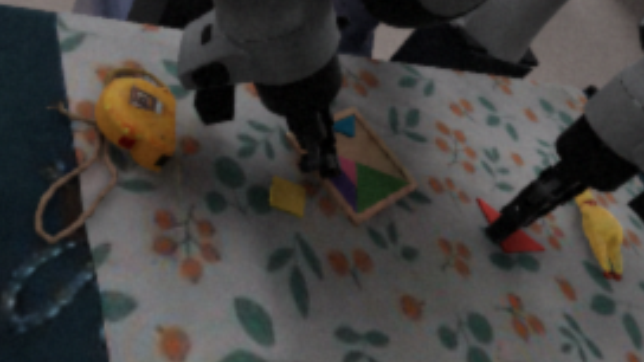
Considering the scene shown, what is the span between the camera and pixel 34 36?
1.741 feet

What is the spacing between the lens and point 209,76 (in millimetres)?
454

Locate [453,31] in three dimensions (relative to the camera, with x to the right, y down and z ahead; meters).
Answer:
(0.218, -0.255, 1.006)

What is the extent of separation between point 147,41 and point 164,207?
20.1 centimetres

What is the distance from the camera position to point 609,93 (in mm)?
579

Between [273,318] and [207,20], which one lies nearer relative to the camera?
[207,20]

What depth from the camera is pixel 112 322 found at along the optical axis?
42.9 centimetres

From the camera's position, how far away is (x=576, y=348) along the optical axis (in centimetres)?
67.8

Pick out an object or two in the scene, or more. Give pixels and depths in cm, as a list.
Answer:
- wooden tangram tray (380, 157): 68.6 cm
- yellow tape measure (140, 128): 48.7 cm
- yellow rubber chicken (602, 237): 79.7 cm

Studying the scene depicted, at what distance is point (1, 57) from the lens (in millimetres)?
499

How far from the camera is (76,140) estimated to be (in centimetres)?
49.3

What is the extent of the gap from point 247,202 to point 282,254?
0.058 meters

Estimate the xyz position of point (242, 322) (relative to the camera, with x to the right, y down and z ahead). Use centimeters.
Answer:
(-6.5, 11.1, 48.4)

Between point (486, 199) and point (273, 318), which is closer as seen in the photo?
point (273, 318)

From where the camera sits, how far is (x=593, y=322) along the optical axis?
71.8 centimetres

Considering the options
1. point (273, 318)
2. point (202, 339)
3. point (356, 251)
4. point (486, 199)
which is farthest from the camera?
point (486, 199)

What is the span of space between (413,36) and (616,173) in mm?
567

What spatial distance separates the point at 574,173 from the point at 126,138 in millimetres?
430
